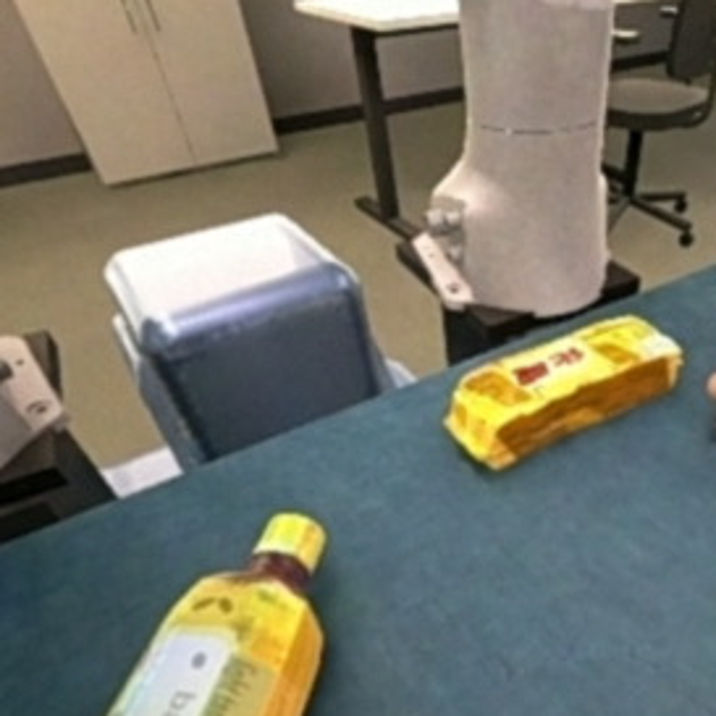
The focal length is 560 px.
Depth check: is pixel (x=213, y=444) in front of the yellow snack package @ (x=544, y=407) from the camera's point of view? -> No
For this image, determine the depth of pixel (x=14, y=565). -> 37.4 cm
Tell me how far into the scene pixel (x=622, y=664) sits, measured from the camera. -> 22.5 cm
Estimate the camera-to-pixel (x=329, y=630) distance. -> 28.3 cm
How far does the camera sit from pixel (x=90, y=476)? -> 55.1 cm
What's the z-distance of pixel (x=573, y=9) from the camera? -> 40.8 cm
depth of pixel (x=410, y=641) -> 26.6 cm
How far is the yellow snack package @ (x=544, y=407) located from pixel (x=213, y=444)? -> 36.0 cm
